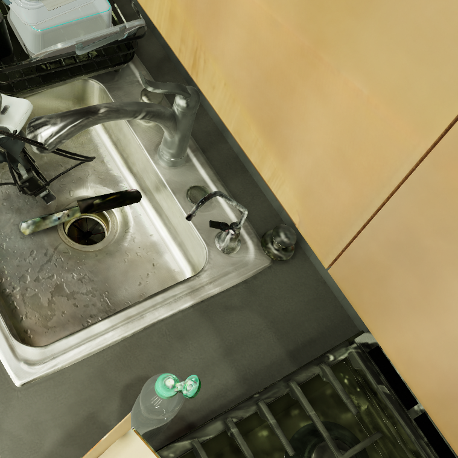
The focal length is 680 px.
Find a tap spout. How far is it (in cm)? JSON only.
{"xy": [63, 130], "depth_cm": 103.0}
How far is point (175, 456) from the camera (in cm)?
93.3
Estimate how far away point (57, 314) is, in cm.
122.1
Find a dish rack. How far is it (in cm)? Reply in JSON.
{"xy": [131, 39], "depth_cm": 122.6}
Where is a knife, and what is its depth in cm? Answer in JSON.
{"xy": [96, 201], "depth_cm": 132.5}
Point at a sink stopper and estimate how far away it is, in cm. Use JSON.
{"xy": [272, 242], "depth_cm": 121.6}
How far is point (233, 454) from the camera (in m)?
1.008
